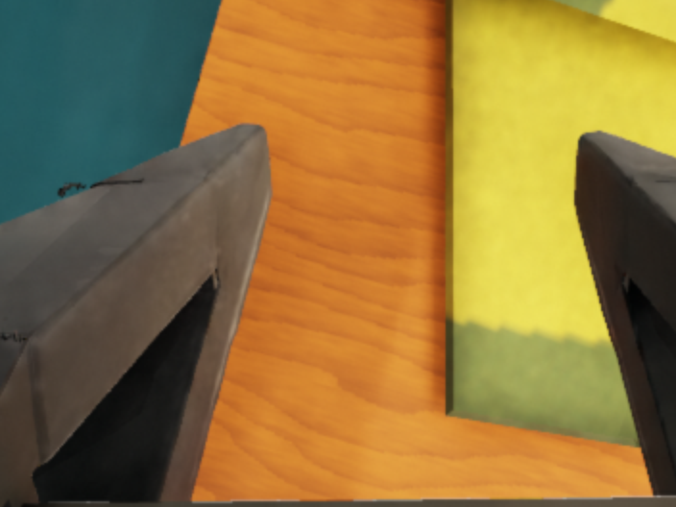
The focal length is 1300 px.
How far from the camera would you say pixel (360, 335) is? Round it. 20 cm.
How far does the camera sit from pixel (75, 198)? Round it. 13 cm.
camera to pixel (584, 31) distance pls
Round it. 19 cm.
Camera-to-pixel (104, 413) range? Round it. 14 cm.
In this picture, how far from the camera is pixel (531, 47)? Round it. 19 cm.
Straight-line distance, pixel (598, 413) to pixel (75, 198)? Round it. 9 cm.
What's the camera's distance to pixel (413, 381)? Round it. 20 cm.
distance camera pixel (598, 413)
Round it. 19 cm.
